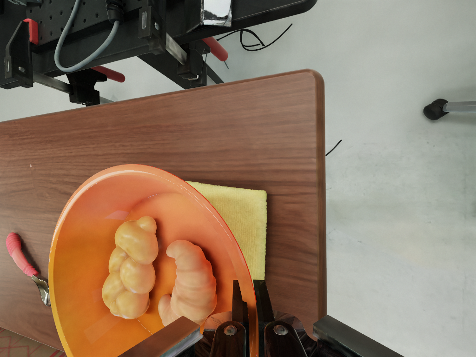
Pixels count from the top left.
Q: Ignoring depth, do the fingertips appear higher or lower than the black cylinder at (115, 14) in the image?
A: In the image, the fingertips appear lower than the black cylinder at (115, 14).
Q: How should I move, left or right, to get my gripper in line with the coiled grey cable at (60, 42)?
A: Hmm, left.
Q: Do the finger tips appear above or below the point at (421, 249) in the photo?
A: The finger tips appear below the point at (421, 249) in the photo.
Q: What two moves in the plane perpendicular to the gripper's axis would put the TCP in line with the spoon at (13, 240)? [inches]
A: Aligning the claw with the spoon at (13, 240) in the gripper's frame takes 13.5 inches left and 1.0 inches down.
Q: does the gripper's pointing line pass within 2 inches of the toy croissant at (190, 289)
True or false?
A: True
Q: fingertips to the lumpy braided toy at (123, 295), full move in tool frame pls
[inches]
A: Measured from the fingertips in the tool frame, the lumpy braided toy at (123, 295) lies 3.6 inches left, 0.6 inches down and 1.1 inches forward.
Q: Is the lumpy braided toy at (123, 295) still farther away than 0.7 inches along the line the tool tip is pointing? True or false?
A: True
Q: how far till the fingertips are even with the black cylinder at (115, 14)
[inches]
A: 5.6 inches along the approach axis.
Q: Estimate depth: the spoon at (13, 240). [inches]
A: The camera is 12.2 inches from the spoon at (13, 240).
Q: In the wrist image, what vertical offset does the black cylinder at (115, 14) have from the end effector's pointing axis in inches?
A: You need 11.0 inches up.
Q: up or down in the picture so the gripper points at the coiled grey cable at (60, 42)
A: The answer is up.
